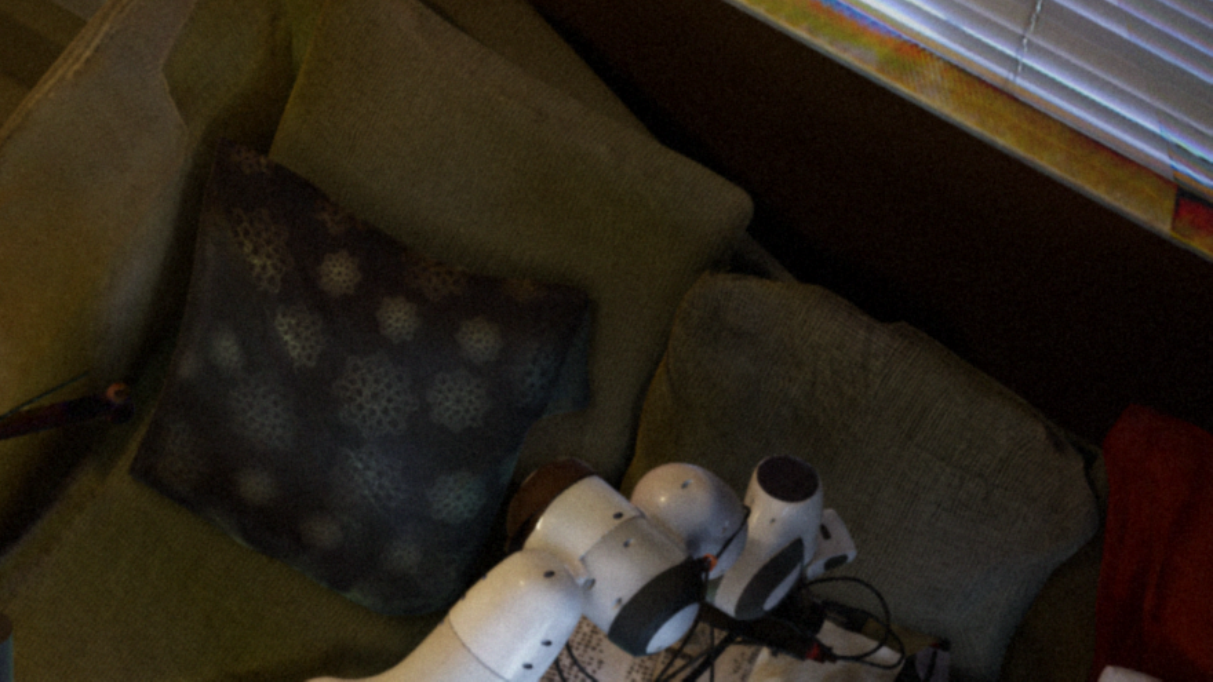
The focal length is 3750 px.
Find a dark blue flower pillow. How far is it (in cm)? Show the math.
Location: (348, 460)
Opposite edges: (182, 324), (515, 465)
Span in the image = √((515 − 182)² + (465 − 324)²) = 362 px
Real span ≈ 44.5 cm
Depth = focal length × real span ÷ span in the image = 3750 × 44.5 ÷ 362 = 461.0 cm
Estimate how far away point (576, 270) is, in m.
4.49
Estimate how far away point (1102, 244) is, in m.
4.56
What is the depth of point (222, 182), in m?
4.53
